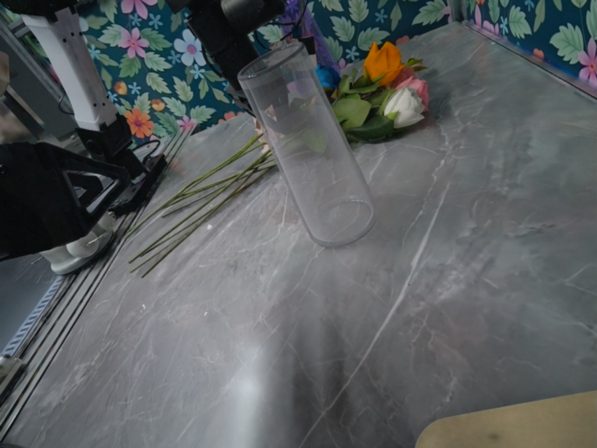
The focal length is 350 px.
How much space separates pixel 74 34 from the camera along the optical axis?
55.9 cm

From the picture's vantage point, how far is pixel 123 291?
50.7cm

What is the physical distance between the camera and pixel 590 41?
42.5 cm

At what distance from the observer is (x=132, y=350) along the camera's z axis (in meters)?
0.402

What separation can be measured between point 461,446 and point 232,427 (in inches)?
7.14

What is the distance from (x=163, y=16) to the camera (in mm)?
863

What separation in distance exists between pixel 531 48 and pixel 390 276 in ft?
1.629

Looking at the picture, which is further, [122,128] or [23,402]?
[122,128]

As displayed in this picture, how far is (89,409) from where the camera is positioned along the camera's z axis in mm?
362

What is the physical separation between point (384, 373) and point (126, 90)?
102.1 cm

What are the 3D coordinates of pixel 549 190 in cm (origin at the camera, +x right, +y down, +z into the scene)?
(23.6, -3.1, 32.7)

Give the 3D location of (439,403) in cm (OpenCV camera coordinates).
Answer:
(9.5, 12.0, 23.4)

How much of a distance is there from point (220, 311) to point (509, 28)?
675 mm

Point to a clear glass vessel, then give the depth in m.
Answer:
[285, 87], 0.286 m

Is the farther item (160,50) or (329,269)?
(160,50)

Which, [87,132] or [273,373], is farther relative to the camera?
[87,132]

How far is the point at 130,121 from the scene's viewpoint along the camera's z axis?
1030 mm

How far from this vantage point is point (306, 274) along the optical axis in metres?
0.377

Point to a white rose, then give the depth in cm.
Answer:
(396, 114), 47.7 cm
